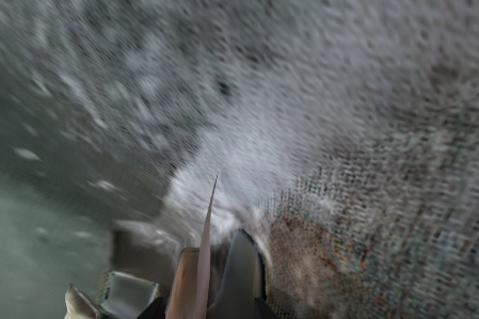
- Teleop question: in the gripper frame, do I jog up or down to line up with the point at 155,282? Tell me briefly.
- Go down.
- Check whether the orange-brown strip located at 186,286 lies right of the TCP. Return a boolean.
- False
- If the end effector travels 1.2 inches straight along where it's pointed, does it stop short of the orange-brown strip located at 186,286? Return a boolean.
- True
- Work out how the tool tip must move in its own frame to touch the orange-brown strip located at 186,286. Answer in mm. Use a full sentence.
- Move 15 millimeters to the left, 26 millimeters down and 46 millimeters forward.
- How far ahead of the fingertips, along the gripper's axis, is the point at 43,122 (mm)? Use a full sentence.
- To be level with the point at 43,122, the gripper must still advance 41 millimeters.
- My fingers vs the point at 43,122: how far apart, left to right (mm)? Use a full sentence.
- Seen from the wrist camera, the point at 43,122 is offset from the fingertips by 83 millimeters to the left.
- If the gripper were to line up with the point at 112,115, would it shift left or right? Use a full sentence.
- Relative to the gripper, the point at 112,115 is on the left.
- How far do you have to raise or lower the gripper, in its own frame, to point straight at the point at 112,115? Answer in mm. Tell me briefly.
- Shift 80 millimeters up.
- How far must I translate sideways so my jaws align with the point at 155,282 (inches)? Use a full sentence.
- The TCP must translate sideways to align with the point at 155,282, by 2.1 inches to the left.
